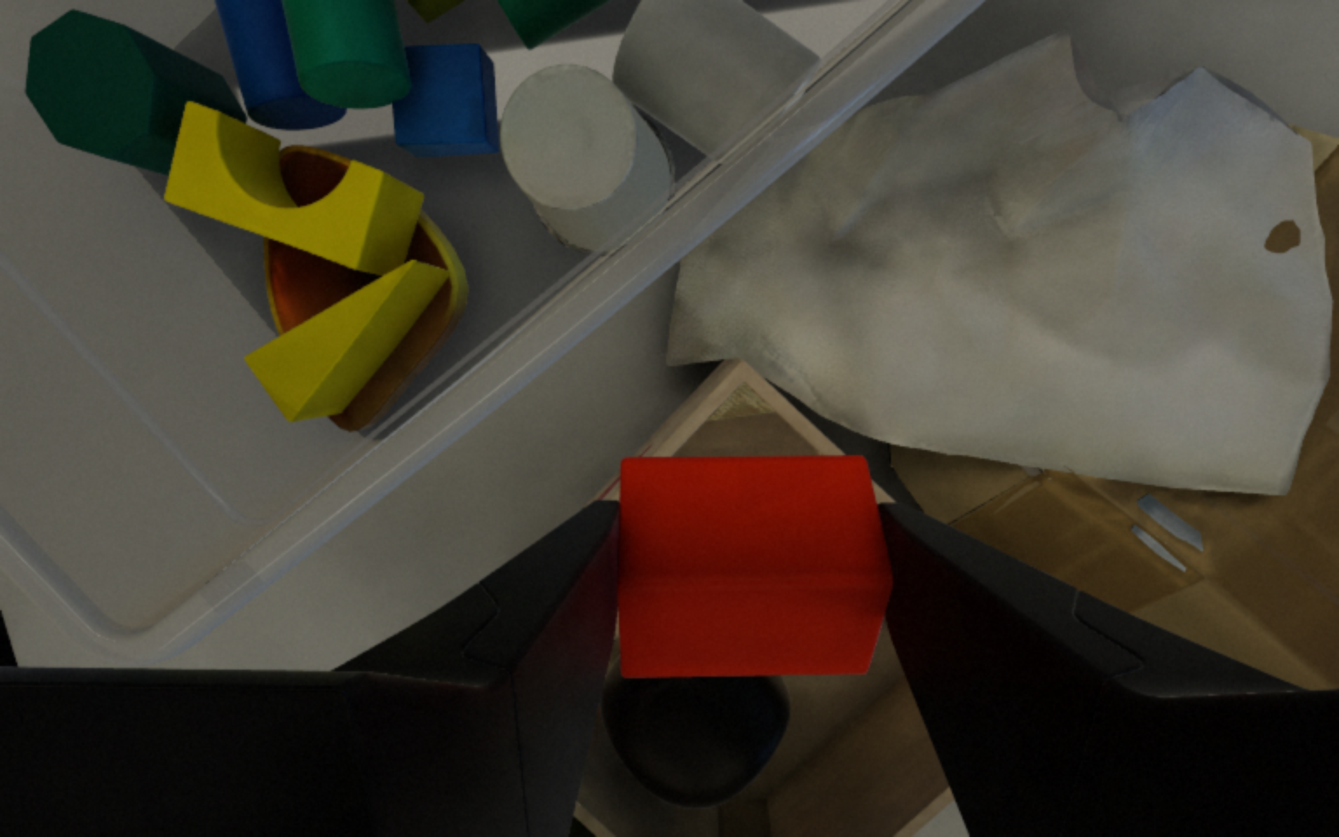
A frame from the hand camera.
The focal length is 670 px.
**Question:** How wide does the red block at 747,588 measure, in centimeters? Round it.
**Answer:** 4 cm

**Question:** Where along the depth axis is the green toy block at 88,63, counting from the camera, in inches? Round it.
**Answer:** 8 in

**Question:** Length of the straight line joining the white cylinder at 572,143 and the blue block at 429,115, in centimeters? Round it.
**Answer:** 6 cm

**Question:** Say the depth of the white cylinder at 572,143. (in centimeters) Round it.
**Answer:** 18 cm

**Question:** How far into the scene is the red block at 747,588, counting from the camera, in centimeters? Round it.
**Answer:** 10 cm

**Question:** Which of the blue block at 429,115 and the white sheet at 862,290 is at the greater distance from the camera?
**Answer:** The blue block

